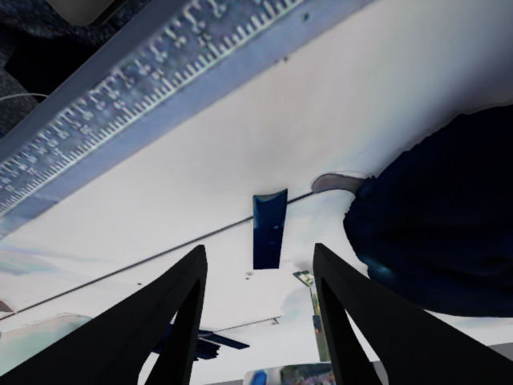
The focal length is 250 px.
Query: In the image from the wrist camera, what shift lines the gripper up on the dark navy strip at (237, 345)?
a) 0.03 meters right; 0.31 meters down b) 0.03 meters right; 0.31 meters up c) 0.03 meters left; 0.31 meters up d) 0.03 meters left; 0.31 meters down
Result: d
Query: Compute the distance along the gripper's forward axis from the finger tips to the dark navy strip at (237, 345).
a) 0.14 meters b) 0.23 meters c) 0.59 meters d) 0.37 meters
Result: a
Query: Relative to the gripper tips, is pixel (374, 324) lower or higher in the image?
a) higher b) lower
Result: b
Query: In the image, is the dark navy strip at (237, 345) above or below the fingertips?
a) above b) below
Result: b
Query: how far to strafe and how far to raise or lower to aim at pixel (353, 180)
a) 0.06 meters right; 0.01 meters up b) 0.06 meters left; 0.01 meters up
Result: a
